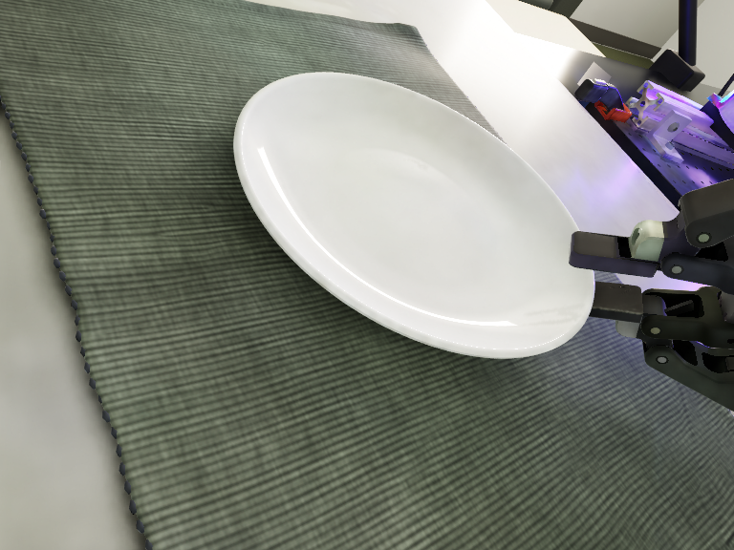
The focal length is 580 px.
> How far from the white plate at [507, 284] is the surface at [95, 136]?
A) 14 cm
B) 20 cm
B
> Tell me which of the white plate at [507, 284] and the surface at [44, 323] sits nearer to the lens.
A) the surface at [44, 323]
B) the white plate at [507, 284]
A
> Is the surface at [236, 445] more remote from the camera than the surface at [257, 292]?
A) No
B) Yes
A
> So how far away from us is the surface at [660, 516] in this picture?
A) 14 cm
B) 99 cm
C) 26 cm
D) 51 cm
C
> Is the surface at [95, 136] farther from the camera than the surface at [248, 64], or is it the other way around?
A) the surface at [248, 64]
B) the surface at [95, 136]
A
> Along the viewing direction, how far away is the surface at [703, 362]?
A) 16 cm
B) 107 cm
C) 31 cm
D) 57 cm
C
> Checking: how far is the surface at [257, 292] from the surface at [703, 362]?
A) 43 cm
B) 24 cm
B
